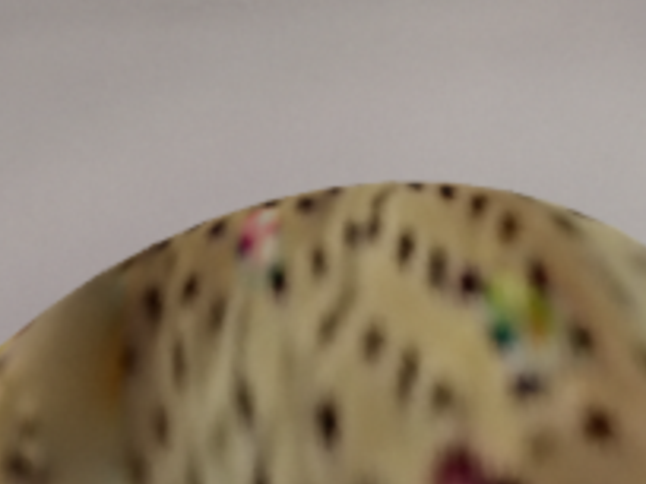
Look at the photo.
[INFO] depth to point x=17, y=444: 74 mm
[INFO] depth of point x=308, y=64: 133 mm
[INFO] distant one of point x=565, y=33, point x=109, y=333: point x=565, y=33
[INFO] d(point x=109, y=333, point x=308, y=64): 65 mm
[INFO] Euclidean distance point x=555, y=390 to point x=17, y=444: 35 mm
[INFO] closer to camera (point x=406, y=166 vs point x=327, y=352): point x=327, y=352
